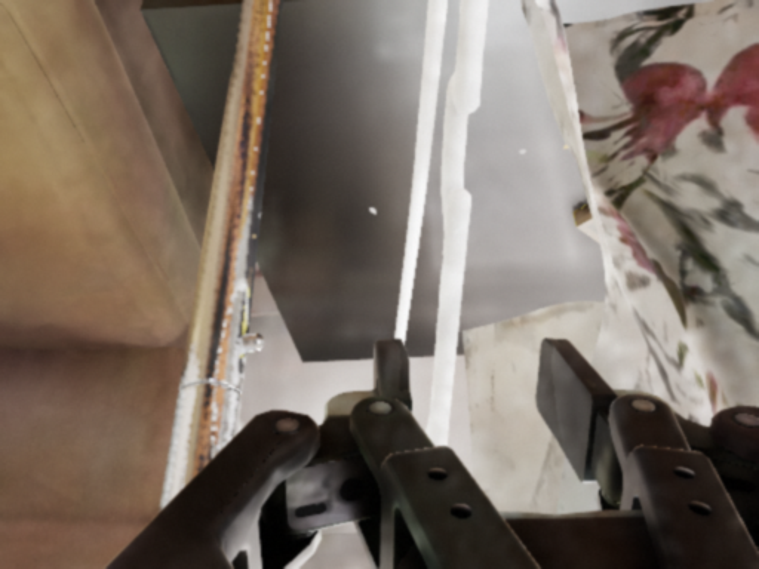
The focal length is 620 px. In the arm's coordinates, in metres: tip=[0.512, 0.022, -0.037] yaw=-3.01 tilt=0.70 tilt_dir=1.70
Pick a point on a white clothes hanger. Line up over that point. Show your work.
White clothes hanger: pixel (448, 325)
Spot straight below the gripper: (461, 288)
Gap right in the picture ≈ -0.003 m
Gap up in the picture ≈ -0.011 m
Picture right, in the arm's axes = (cos(yaw), sin(yaw)) = (cos(-3.01), sin(-3.01)) = (-0.991, -0.131)
Picture up, in the arm's axes = (-sin(yaw), cos(yaw)) = (0.131, -0.991)
Move = gap right × picture right + gap up × picture up = -0.003 × (-0.991, -0.131) + (-0.011) × (0.131, -0.991) = (0.002, 0.011) m
Target = tip + move = (0.512, 0.022) + (0.002, 0.011) = (0.514, 0.033) m
Length of the move = √(0.002² + 0.011²) = 0.011 m
Lined up to begin with (within 0.02 m)? 0.011 < 0.02, so yes
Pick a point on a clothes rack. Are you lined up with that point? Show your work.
Clothes rack: pixel (252, 73)
Spot straight below the gripper: (461, 288)
Gap right in the picture ≈ -0.087 m
Gap up in the picture ≈ -0.067 m, ignoring height (the point only appears above the landing spot because of the viewpoint)
Picture right, in the arm's axes = (cos(yaw), sin(yaw)) = (cos(-3.01), sin(-3.01)) = (-0.991, -0.131)
Picture up, in the arm's axes = (-sin(yaw), cos(yaw)) = (0.131, -0.991)
Move = gap right × picture right + gap up × picture up = -0.087 × (-0.991, -0.131) + (-0.067) × (0.131, -0.991) = (0.077, 0.078) m
Target = tip + move = (0.512, 0.022) + (0.077, 0.078) = (0.589, 0.100) m
Length of the move = √(0.077² + 0.078²) = 0.110 m
Lined up (within 0.02 m)? 0.110 ≥ 0.02, so no
